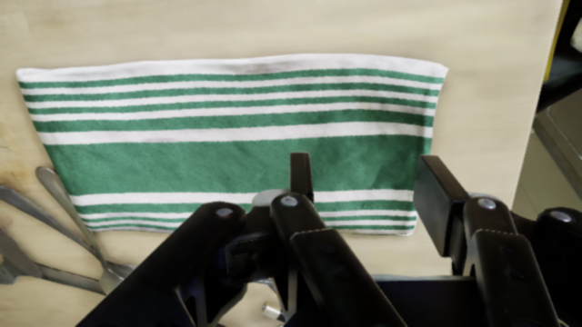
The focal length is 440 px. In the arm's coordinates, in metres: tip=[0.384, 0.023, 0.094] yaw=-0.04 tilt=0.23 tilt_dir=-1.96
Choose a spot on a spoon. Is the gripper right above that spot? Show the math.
Spoon: at (28, 206)
Going straight down, the gripper lands at: (348, 27)
Error right in the image: about -0.286 m
Error up in the image: about -0.187 m
Image right, in the arm's axes = (cos(yaw), sin(yaw)) = (cos(-0.04), sin(-0.04)) = (0.999, -0.040)
Image up, in the arm's axes = (-sin(yaw), cos(yaw)) = (0.040, 0.999)
Move = error right * image right + error up * image up = -0.286 * (0.999, -0.040) + (-0.187) * (0.040, 0.999) = (-0.293, -0.175) m
New position = tip + move = (0.384, 0.023) + (-0.293, -0.175) = (0.091, -0.152) m
Length of the move = sqrt((-0.293)^2 + (-0.175)^2) = 0.341 m
Lined up (within 0.02 m)? 0.341 >= 0.02, so no
